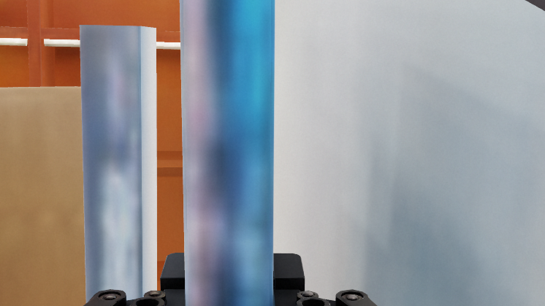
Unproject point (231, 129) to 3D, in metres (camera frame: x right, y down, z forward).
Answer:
(-0.009, -0.005, 0.143)

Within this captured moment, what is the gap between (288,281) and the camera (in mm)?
165

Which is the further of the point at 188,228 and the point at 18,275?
the point at 18,275

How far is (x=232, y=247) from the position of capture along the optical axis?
14.8cm

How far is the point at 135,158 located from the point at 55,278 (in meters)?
0.763

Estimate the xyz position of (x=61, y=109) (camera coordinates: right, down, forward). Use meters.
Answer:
(-0.296, -0.060, 0.934)

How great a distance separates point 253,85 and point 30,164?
85.6 cm

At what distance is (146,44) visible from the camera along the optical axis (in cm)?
27.8

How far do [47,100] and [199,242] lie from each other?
2.769ft

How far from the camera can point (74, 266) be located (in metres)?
0.941

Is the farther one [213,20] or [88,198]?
[88,198]

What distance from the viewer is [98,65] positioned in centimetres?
23.5

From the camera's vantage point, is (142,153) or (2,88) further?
(2,88)

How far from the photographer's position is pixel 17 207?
36.54 inches

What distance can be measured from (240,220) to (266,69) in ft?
0.109

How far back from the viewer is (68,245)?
3.083ft

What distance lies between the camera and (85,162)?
9.47 inches
